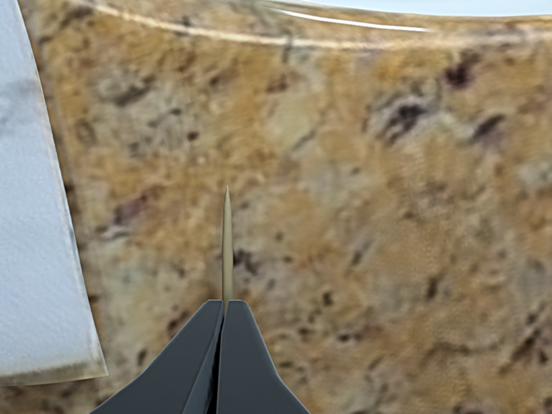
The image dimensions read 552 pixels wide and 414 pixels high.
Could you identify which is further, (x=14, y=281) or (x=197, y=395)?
(x=14, y=281)

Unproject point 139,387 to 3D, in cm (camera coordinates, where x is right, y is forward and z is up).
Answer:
(-1.7, 8.2, -2.2)

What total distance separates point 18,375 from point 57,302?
0.62 inches

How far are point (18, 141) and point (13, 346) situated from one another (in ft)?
0.128

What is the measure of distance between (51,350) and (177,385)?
2.19 inches

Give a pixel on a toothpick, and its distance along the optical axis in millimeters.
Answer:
(225,251), 122 millimeters

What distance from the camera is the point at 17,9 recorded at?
0.127 metres

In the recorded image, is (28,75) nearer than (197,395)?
No

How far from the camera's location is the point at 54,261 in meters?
0.128

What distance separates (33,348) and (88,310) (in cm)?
1.3

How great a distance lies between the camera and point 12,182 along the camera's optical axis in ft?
0.419

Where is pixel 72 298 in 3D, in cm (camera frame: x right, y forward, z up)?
(-3.9, 12.9, -1.7)

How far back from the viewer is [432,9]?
0.224 metres

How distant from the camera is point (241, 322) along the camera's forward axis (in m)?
0.106

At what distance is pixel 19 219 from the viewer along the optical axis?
0.128 metres

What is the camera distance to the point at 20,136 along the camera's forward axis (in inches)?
5.03

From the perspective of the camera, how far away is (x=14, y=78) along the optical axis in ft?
0.419
